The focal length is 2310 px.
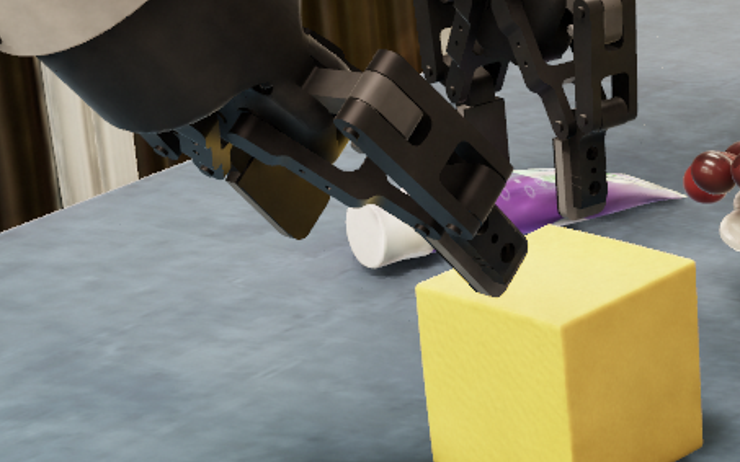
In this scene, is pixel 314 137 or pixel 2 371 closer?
pixel 314 137

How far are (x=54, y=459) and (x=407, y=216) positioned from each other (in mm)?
238

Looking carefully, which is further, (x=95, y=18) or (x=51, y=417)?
(x=51, y=417)

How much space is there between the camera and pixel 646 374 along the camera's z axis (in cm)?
78.8

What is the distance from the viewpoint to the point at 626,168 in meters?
1.12

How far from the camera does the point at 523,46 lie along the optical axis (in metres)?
0.99

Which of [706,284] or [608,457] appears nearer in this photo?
[608,457]

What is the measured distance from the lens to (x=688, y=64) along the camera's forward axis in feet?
4.21

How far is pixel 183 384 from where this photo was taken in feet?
3.00

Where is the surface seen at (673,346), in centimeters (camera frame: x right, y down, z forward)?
(10.5, 4.0, 79.6)

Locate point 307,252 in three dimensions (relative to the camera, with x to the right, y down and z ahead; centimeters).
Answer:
(-2.8, 1.0, 104.6)

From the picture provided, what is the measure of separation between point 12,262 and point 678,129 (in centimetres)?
34.5

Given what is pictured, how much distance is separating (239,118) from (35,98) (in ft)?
1.92

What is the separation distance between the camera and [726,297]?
952 millimetres

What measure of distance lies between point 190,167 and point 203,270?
154 millimetres

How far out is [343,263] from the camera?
1.03m

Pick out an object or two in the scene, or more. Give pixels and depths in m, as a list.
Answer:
- yellow cube (621, 320): 0.774 m

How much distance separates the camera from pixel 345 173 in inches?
26.44
